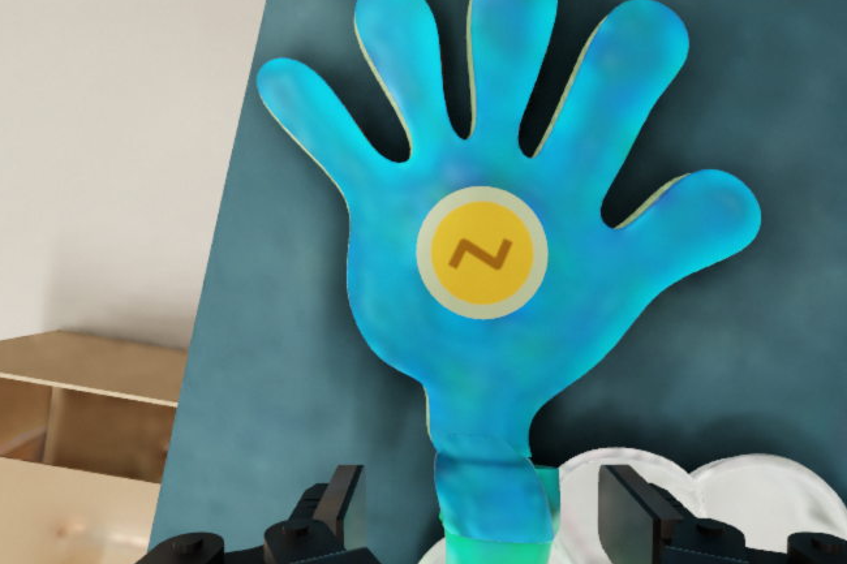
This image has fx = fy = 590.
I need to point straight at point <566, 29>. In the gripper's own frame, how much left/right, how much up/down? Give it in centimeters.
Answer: right 2.5 cm and up 12.9 cm
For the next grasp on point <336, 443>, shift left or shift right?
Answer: left
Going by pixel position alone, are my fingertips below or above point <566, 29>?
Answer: below
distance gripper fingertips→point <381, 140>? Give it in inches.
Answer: 4.1 in
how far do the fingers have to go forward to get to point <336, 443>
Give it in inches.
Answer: 0.9 in
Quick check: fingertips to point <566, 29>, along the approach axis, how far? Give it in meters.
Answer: 0.022 m
